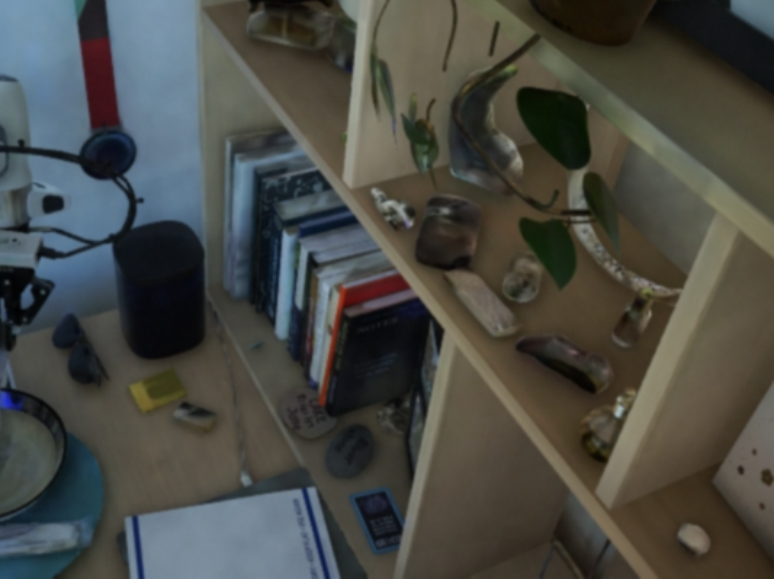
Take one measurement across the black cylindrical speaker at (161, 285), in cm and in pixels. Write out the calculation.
Actual size ≈ 19.6 cm
Opposite edges: (155, 222), (169, 356)
Size in pixels = √((169 - 155)² + (356 - 222)²) = 135 px
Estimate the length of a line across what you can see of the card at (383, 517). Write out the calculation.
Actual size ≈ 5.3 cm
Opposite edges: (361, 527), (399, 511)
Size in pixels = √((399 - 361)² + (527 - 511)²) = 41 px
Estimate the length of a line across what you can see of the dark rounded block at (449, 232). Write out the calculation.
Actual size ≈ 5.0 cm
Opposite edges: (421, 225), (476, 239)
Size in pixels = √((476 - 421)² + (239 - 225)²) = 57 px
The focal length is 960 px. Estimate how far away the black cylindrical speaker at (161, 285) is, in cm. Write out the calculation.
Distance from the camera = focal length · actual size / size in pixels = 960 · 19.6 / 135 = 139.4 cm
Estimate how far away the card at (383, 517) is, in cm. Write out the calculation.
Distance from the camera = focal length · actual size / size in pixels = 960 · 5.3 / 41 = 124.1 cm
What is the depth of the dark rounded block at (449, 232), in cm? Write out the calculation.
Distance from the camera = focal length · actual size / size in pixels = 960 · 5.0 / 57 = 84.2 cm
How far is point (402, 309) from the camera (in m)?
1.22
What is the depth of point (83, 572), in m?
1.14
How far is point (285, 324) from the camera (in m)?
1.40
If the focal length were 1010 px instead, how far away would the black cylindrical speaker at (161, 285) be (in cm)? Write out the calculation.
Distance from the camera = focal length · actual size / size in pixels = 1010 · 19.6 / 135 = 146.6 cm
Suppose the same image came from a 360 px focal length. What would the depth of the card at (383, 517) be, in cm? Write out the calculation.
Distance from the camera = focal length · actual size / size in pixels = 360 · 5.3 / 41 = 46.5 cm
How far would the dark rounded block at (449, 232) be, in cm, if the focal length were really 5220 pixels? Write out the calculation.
Distance from the camera = focal length · actual size / size in pixels = 5220 · 5.0 / 57 = 457.9 cm
